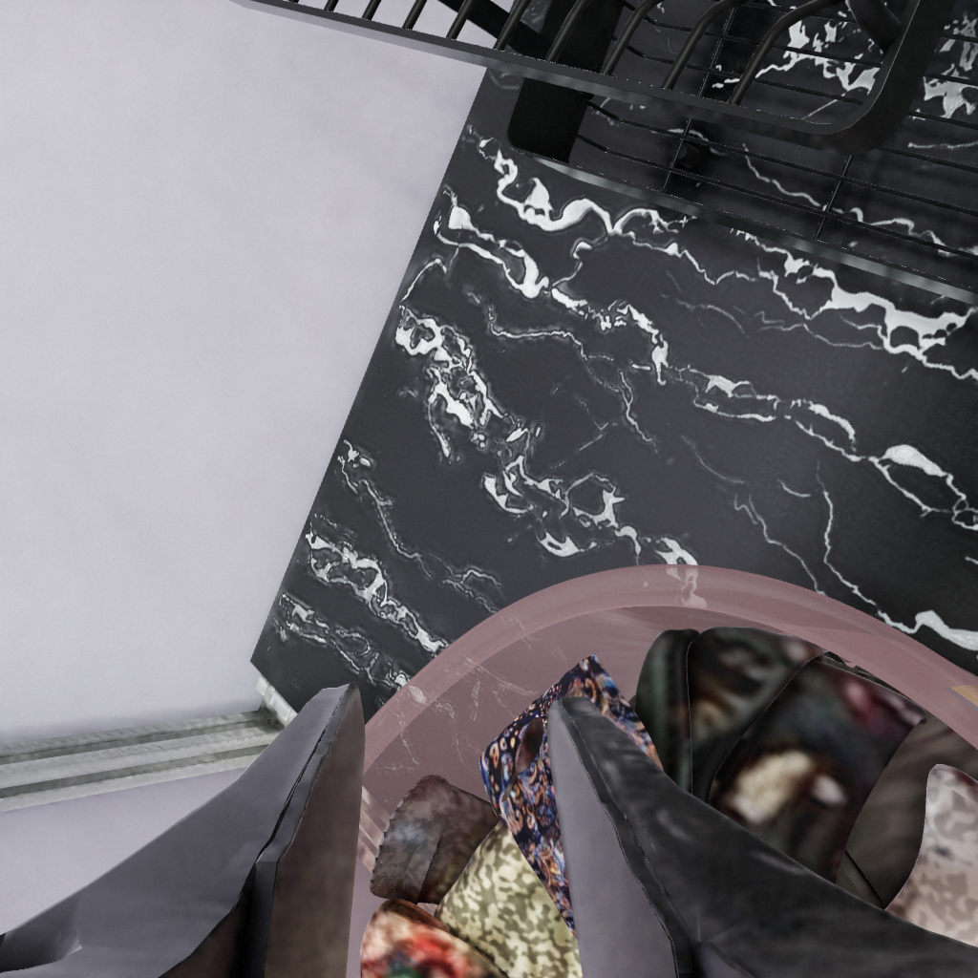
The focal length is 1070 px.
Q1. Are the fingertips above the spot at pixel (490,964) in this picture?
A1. Yes

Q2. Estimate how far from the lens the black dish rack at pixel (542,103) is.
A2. 515mm

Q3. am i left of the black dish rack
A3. Yes

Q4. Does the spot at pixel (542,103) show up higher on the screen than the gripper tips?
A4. Yes

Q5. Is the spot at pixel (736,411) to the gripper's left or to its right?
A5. Right

